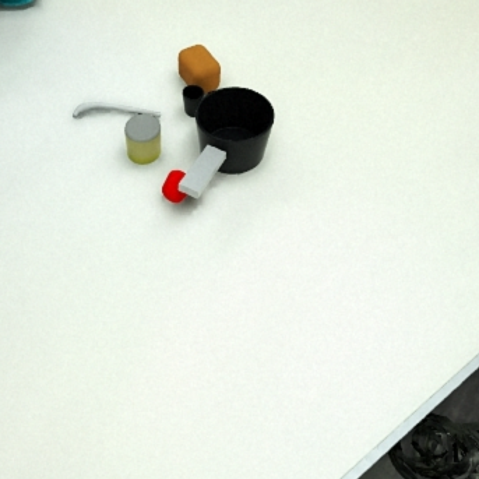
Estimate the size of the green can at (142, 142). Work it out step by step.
True span ≈ 6.3 cm
Edges: (141, 114), (144, 164)
Span in pixels = √((144 - 141)² + (164 - 114)²) = 50 px
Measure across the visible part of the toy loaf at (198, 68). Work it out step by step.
True span ≈ 5.4 cm
Edges: (184, 81), (213, 56)
Span in pixels = √((213 - 184)² + (81 - 56)²) = 38 px
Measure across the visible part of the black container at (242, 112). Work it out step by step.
True span ≈ 8.9 cm
Edges: (198, 137), (265, 153)
Span in pixels = √((265 - 198)² + (153 - 137)²) = 69 px
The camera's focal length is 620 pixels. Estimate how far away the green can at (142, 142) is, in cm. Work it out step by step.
Distance = focal length × true span / span in pixels = 620 × 6.3 / 50 = 78.1 cm
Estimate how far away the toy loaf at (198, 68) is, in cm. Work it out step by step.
Distance = focal length × true span / span in pixels = 620 × 5.4 / 38 = 88.1 cm
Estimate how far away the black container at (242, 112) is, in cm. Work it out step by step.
Distance = focal length × true span / span in pixels = 620 × 8.9 / 69 = 80.0 cm
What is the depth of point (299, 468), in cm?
61.9
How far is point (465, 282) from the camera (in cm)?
74.7
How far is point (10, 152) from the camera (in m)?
0.806
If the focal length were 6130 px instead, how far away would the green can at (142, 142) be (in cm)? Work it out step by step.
Distance = focal length × true span / span in pixels = 6130 × 6.3 / 50 = 772.4 cm
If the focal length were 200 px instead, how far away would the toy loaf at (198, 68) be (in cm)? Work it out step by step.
Distance = focal length × true span / span in pixels = 200 × 5.4 / 38 = 28.4 cm
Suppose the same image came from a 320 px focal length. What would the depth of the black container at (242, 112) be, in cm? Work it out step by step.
Distance = focal length × true span / span in pixels = 320 × 8.9 / 69 = 41.3 cm
